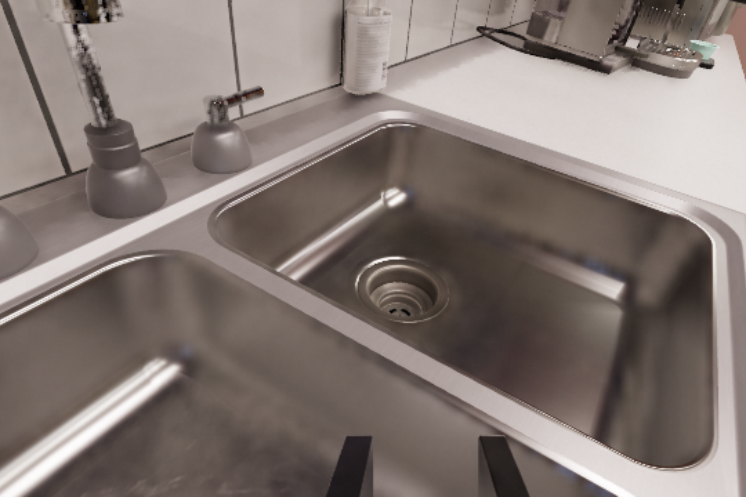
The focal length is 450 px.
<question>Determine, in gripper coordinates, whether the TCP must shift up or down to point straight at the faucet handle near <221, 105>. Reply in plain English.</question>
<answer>In the gripper's own frame, pointing straight at the faucet handle near <221, 105> requires the gripper to move up.</answer>
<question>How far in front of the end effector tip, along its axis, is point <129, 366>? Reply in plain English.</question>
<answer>Projected onto the approach axis, the distance from the fingertips to point <129, 366> comes to 25 centimeters.</answer>
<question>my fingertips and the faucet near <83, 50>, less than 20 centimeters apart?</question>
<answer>No.</answer>
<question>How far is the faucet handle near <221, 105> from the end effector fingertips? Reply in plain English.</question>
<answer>The faucet handle near <221, 105> lies roughly 40 centimeters from the fingertips.</answer>
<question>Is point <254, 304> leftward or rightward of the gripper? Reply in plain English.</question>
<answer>Horizontally, point <254, 304> is offset from the gripper to the left.</answer>
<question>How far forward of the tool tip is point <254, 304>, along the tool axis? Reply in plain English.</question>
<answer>Along the gripper's pointing direction, point <254, 304> lies ahead of the fingertips by 21 centimeters.</answer>
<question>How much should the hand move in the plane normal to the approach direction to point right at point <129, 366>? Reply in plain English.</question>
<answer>The alignment correction needed for point <129, 366> in the gripper's frame is 24 centimeters left and 5 centimeters down.</answer>
